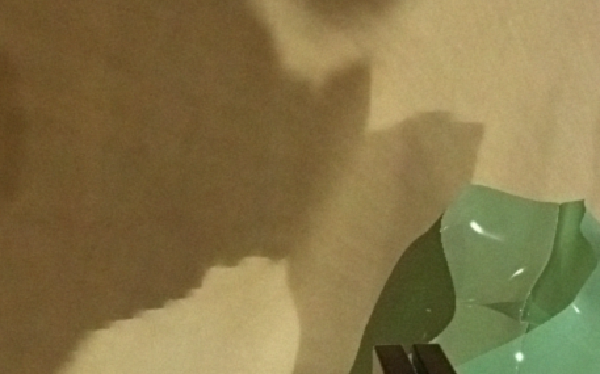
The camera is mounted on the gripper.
The depth gap between point (179, 257) and the farther point (460, 138) is fifteen centimetres.
The depth gap between point (91, 302) and the farther point (296, 240) is seven centimetres.
The depth gap between point (20, 196) and the farther point (238, 249) is seven centimetres.
From the lens, point (99, 58) is about fifteen centimetres away.
The direct distance between point (99, 58) and point (91, 302) works out to six centimetres.
The vector from point (20, 196) to point (179, 257) has a length of six centimetres.
